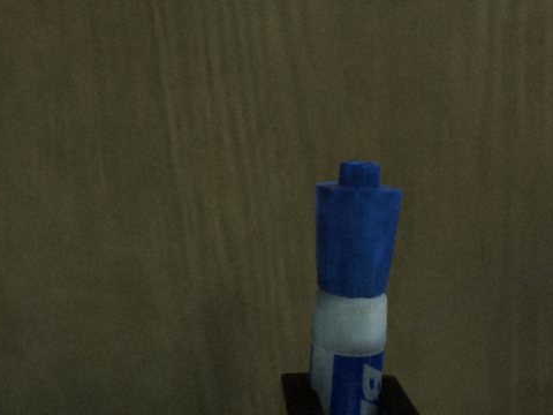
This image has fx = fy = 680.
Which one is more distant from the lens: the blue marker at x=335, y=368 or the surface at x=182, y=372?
the surface at x=182, y=372
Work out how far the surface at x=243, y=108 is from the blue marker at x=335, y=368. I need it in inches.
4.6 inches
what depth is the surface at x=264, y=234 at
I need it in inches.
9.7 inches
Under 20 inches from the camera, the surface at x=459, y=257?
yep
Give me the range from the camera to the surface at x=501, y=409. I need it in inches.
10.4 inches
